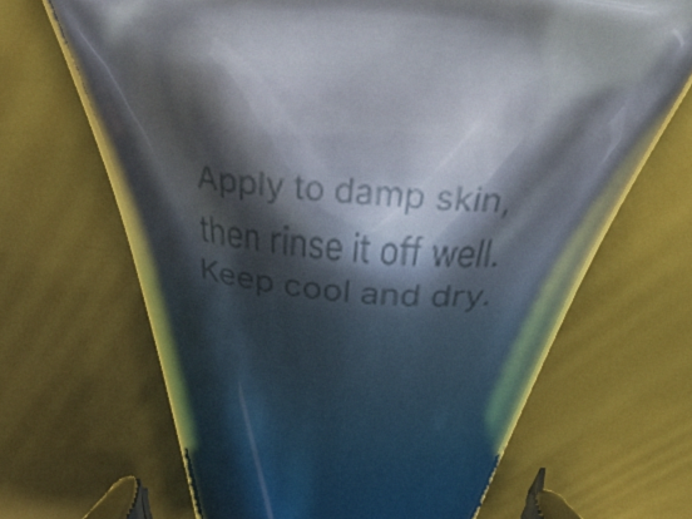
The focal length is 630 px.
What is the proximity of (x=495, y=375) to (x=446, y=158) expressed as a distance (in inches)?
0.91

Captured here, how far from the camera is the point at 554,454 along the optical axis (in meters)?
0.10

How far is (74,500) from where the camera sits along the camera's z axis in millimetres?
116

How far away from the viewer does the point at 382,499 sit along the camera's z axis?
0.219ft

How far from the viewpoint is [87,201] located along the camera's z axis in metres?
0.07

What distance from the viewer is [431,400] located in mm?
61

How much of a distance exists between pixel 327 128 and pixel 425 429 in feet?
0.10

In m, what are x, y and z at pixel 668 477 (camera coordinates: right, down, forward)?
(0.053, 0.036, 0.106)

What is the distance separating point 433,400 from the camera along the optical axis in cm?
6.1

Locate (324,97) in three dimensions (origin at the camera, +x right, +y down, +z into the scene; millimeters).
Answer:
(-2, -13, 50)

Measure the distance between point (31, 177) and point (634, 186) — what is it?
0.07m

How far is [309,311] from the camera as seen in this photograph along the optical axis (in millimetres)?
56

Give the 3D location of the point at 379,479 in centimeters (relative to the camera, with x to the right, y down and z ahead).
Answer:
(0.3, 2.3, 6.5)

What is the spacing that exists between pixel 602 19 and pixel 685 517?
0.332 feet

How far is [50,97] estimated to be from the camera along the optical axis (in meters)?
0.07

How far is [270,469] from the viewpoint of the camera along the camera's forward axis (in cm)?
6.6

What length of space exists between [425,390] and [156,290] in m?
0.03
